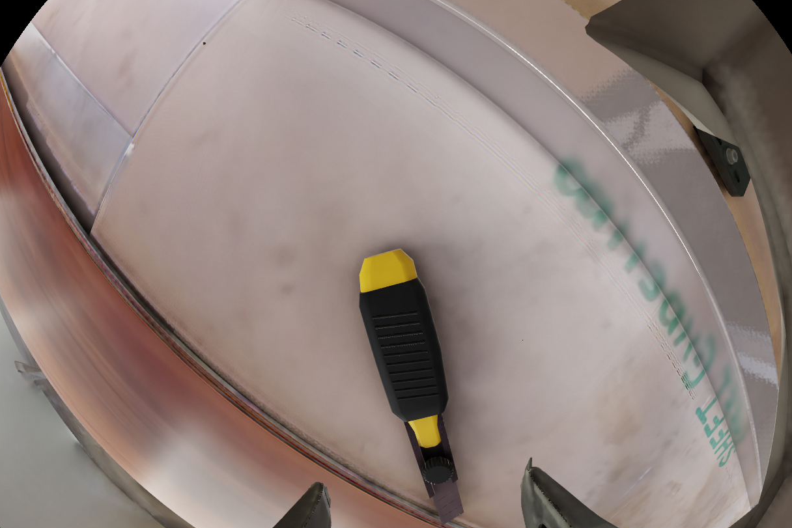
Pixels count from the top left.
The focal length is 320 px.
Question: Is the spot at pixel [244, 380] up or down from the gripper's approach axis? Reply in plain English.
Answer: In the gripper frame, the vertical direction toward the spot at pixel [244, 380] is down.

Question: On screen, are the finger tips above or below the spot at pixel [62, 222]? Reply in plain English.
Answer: The finger tips appear below the spot at pixel [62, 222] in the shot.

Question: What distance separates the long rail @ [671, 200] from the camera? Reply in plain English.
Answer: The long rail @ [671, 200] is at a depth of 10.7 cm.

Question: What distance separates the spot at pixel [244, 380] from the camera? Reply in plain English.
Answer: The spot at pixel [244, 380] is at a depth of 17.8 cm.

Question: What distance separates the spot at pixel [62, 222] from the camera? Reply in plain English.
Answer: The spot at pixel [62, 222] is at a depth of 14.5 cm.

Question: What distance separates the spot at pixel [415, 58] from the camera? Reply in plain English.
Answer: The spot at pixel [415, 58] is at a depth of 14.0 cm.

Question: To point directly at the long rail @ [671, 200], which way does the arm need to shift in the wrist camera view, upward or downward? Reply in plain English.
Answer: In the gripper's camera frame, the direction toward the long rail @ [671, 200] is up.

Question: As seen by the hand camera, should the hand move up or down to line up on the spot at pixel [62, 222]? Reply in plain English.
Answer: For the jaws to point directly at the spot at pixel [62, 222], the camera frame direction is up.

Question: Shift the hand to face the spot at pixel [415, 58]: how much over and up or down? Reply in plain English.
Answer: Lining the jaws up with the spot at pixel [415, 58] requires a translation of 0.2 cm left and 16.8 cm up.

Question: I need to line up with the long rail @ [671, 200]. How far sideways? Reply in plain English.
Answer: The off-center distance of the long rail @ [671, 200] from the gripper centerline is 11.8 cm right.

